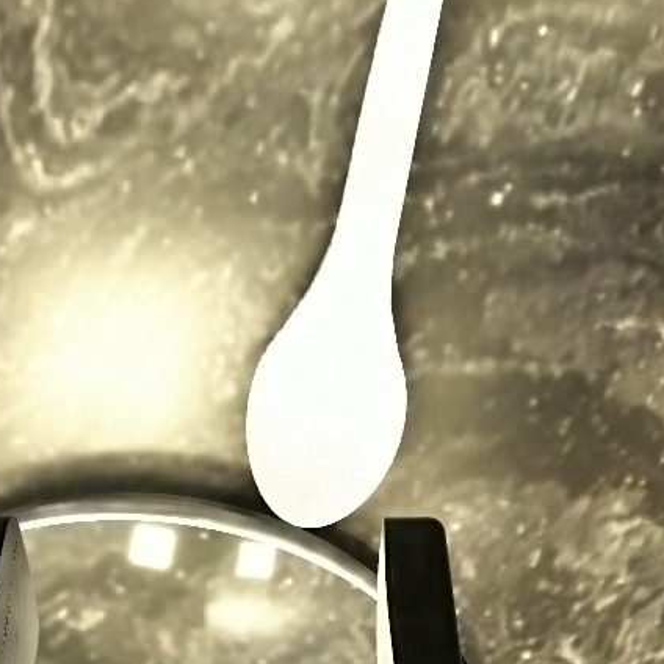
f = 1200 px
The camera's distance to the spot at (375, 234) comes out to 234 mm.
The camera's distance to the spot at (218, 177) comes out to 236 mm.
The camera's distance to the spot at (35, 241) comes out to 242 mm.
